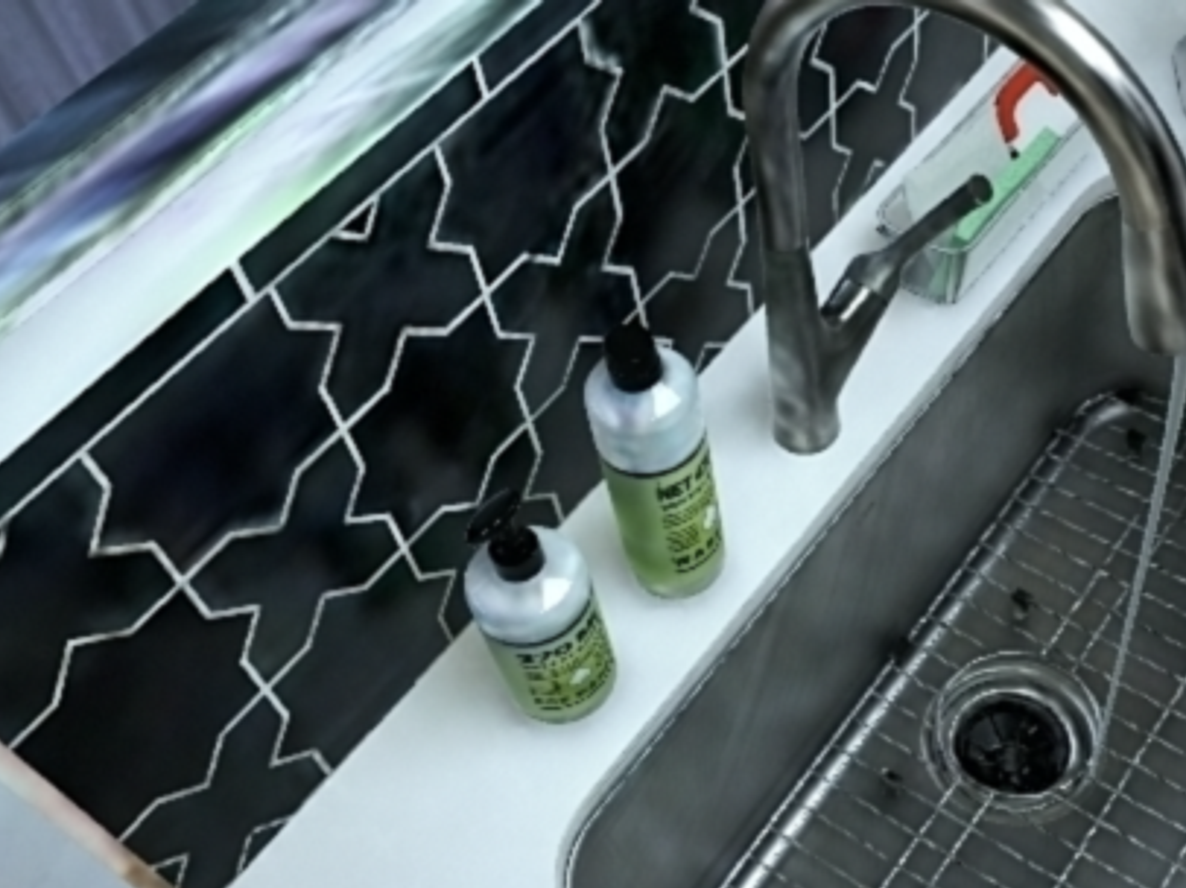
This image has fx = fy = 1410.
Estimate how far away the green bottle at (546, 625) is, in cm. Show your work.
Physical span ≈ 6.5 cm
Endpoints: (488, 645), (601, 608)
Span in the image = √((601 - 488)² + (645 - 608)²) = 119 px
Depth = focal length · physical span / span in the image = 1410 · 6.5 / 119 = 77.0 cm
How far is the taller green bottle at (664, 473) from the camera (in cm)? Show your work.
Physical span ≈ 6.0 cm
Endpoints: (608, 488), (712, 462)
Span in the image = √((712 - 608)² + (488 - 462)²) = 107 px
Depth = focal length · physical span / span in the image = 1410 · 6.0 / 107 = 79.1 cm
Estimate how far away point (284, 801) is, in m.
0.81
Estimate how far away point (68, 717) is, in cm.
63.4
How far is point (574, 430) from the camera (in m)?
0.88
